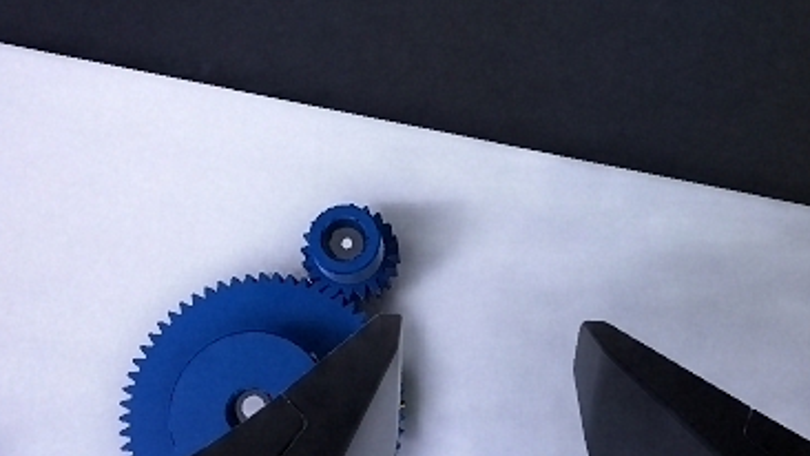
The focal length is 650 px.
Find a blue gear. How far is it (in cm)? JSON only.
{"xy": [357, 273], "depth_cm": 13.9}
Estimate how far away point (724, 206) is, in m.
0.16
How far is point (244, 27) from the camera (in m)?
0.18
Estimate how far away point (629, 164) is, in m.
0.17
